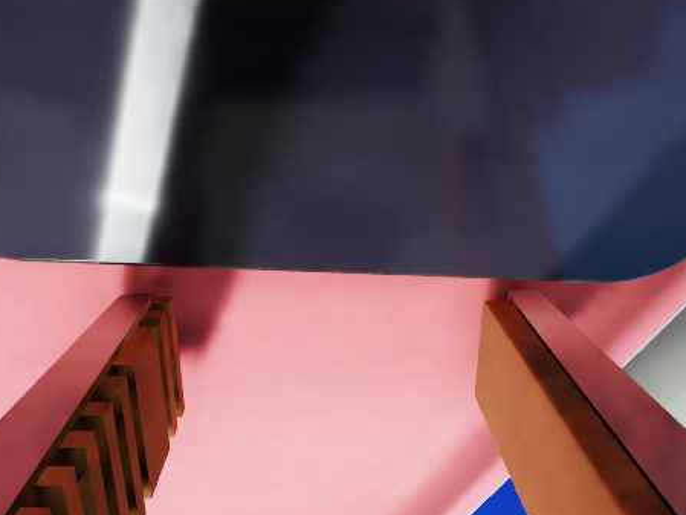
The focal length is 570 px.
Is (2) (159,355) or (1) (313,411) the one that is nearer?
(2) (159,355)

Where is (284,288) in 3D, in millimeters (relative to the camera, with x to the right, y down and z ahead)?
(-7, 4, 71)

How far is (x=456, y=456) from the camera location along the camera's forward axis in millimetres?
95

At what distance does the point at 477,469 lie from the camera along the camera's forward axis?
9.8 cm

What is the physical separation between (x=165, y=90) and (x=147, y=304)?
0.101 ft

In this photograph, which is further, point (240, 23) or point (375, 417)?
point (375, 417)

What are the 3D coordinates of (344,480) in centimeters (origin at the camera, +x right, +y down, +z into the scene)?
(0.0, 3.8, 9.9)

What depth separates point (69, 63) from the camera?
4.4 cm

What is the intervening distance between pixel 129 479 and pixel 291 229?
0.092 feet

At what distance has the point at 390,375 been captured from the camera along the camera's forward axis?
82mm

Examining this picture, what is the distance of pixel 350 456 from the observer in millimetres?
94

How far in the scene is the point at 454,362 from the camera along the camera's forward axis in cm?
8.1

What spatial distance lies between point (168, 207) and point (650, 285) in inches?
2.32

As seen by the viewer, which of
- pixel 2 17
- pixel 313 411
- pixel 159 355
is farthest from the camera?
pixel 313 411

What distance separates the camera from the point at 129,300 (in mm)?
69

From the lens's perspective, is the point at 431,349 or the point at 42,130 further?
the point at 431,349

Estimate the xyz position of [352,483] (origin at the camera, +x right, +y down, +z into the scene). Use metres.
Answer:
(0.002, 0.039, 0.100)

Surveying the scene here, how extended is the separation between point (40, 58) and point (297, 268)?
2.9cm

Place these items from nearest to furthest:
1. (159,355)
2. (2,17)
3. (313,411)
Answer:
(2,17)
(159,355)
(313,411)

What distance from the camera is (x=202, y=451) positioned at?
9.2 centimetres

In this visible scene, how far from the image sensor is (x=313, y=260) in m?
0.058

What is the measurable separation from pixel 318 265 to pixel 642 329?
0.048 m
